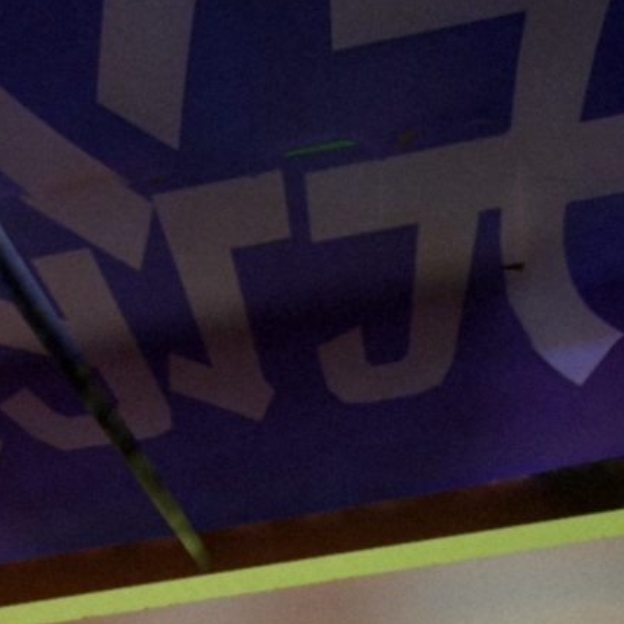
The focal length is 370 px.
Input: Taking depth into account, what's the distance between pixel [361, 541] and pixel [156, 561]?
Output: 22.4 inches
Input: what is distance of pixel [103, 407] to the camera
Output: 21.7 inches
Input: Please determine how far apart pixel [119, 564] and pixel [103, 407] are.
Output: 28.5 inches
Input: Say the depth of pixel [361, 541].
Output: 39.4 inches
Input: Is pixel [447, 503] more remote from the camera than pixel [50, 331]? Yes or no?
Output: Yes
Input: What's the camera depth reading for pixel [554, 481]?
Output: 43.7 inches
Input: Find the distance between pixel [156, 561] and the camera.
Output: 38.1 inches
